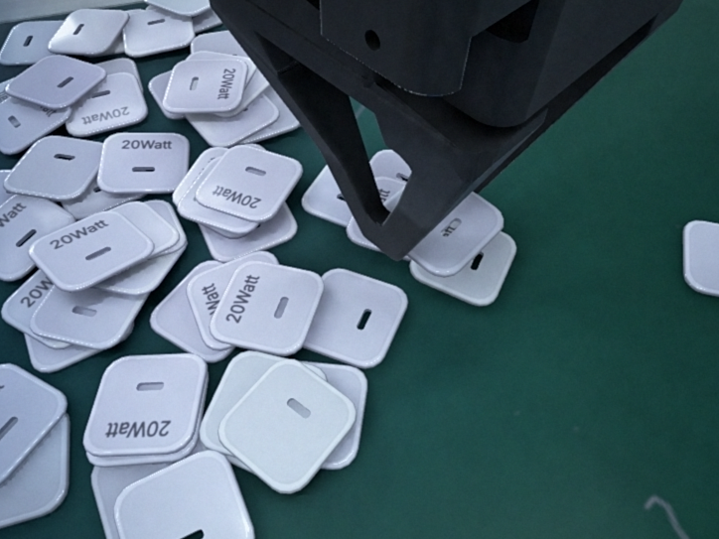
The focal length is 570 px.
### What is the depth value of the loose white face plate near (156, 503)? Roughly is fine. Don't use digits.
sixteen centimetres

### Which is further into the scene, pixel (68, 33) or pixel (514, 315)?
pixel (68, 33)

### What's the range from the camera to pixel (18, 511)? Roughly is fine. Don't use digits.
sixteen centimetres

